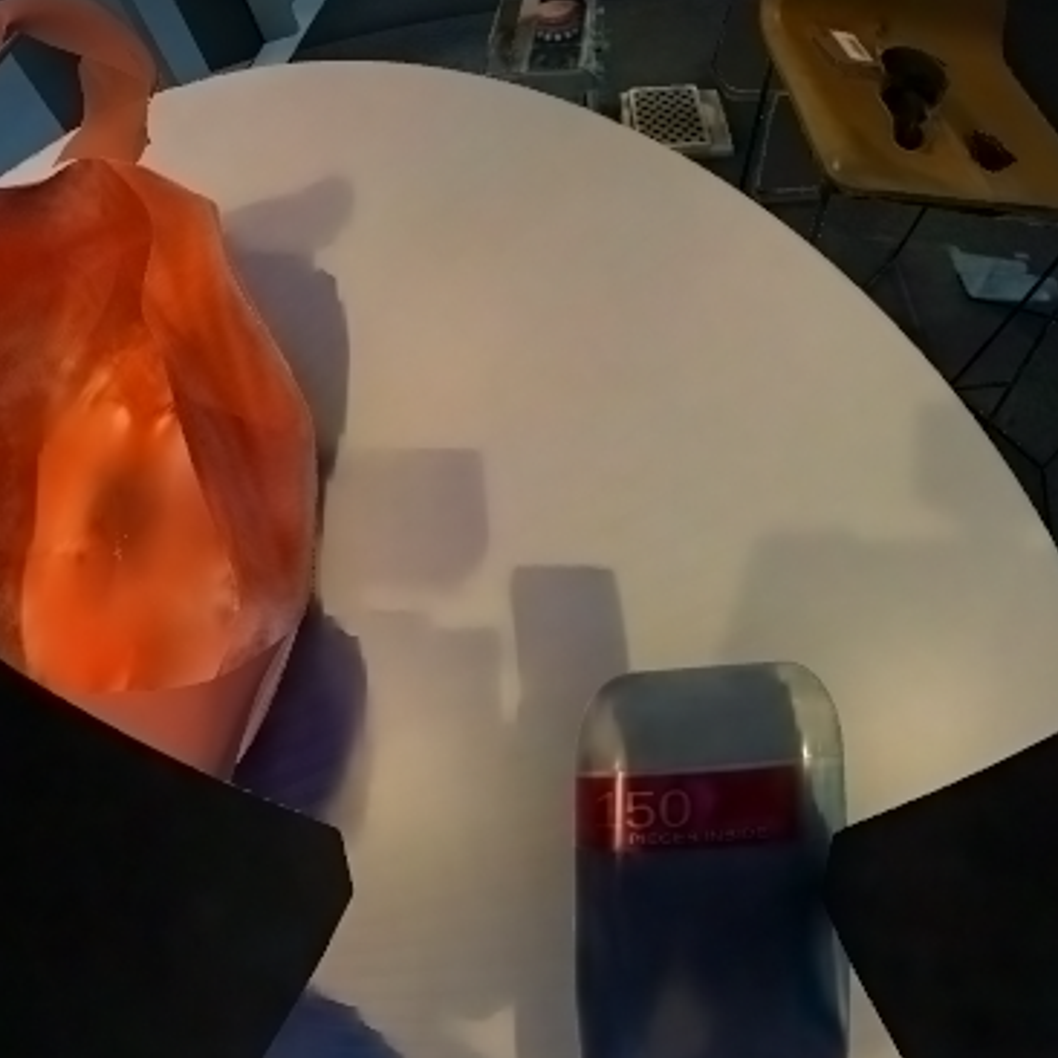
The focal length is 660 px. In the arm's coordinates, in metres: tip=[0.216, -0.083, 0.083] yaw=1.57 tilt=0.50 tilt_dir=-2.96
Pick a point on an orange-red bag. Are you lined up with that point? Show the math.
Orange-red bag: at (13, 478)
Going straight down, the gripper lands at: (592, 867)
Gap right in the image ≈ -0.233 m
Gap up in the image ≈ 0.088 m
Image right, in the arm's axes = (cos(yaw), sin(yaw)) = (cos(1.57), sin(1.57)) = (0.001, 1.000)
Image up, in the arm's axes = (-sin(yaw), cos(yaw)) = (-1.000, 0.001)
Move = gap right · image right + gap up · image up = -0.233 · (0.001, 1.000) + 0.088 · (-1.000, 0.001) = (-0.088, -0.233) m
Goal = tip + move = (0.216, -0.083) + (-0.088, -0.233) = (0.128, -0.316) m
Length of the move = √((-0.088)² + (-0.233)²) = 0.249 m
Lined up (within 0.02 m)? 0.249 ≥ 0.02, so no
